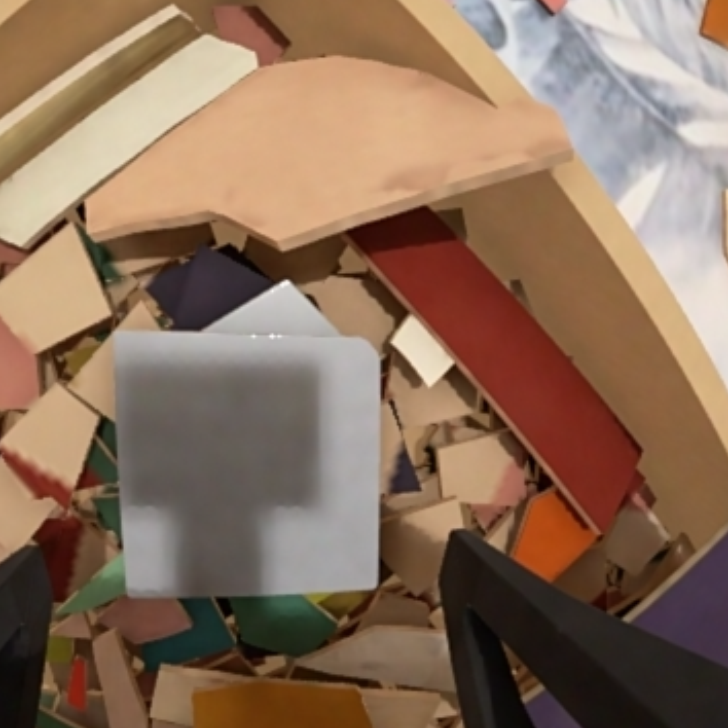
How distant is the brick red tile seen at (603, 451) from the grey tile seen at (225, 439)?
0.111 m
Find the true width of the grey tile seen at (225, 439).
0.064 m
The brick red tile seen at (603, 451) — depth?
0.167 m
